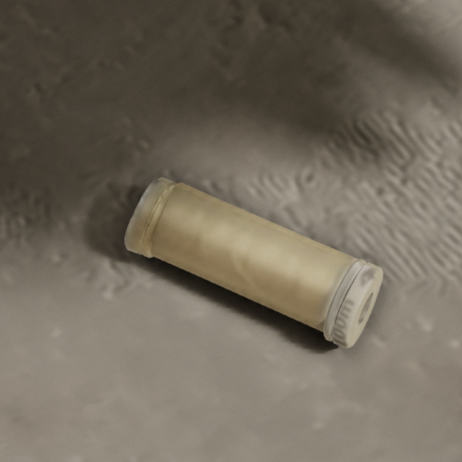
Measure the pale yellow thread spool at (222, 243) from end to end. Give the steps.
Physical span ≈ 5.3 cm
Opposite edges: (137, 205), (371, 311)
Apparent span = √((371 − 137)² + (311 − 205)²) = 257 px
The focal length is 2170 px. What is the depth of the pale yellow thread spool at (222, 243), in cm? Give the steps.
Depth = focal length × physical span ÷ apparent span = 2170 × 5.3 ÷ 257 = 44.8 cm
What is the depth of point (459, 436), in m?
0.439
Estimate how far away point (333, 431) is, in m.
0.443
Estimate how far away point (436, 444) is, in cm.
43.9
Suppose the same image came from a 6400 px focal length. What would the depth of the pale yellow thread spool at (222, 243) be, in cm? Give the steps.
Depth = focal length × physical span ÷ apparent span = 6400 × 5.3 ÷ 257 = 132.0 cm
